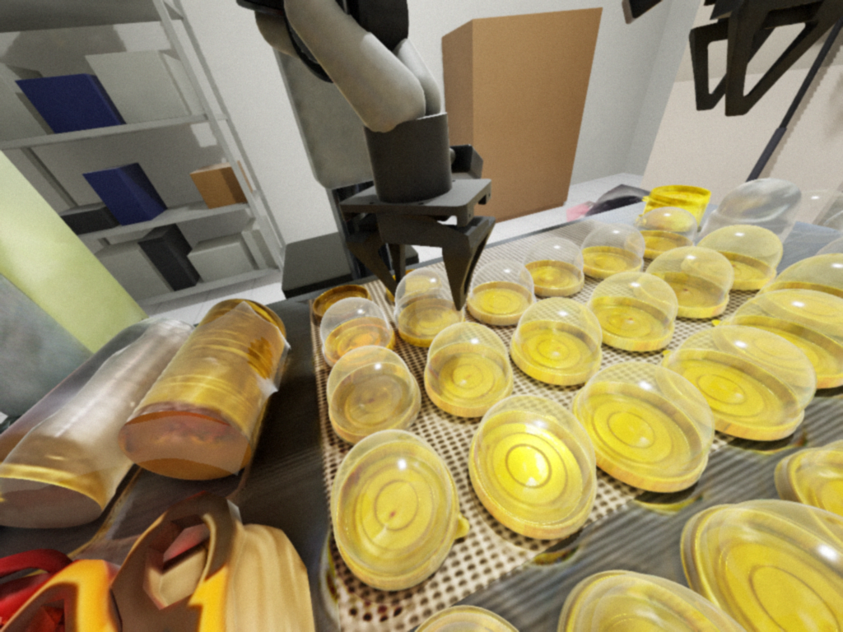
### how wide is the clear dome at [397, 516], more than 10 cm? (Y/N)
N

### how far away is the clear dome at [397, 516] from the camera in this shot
11.9 cm

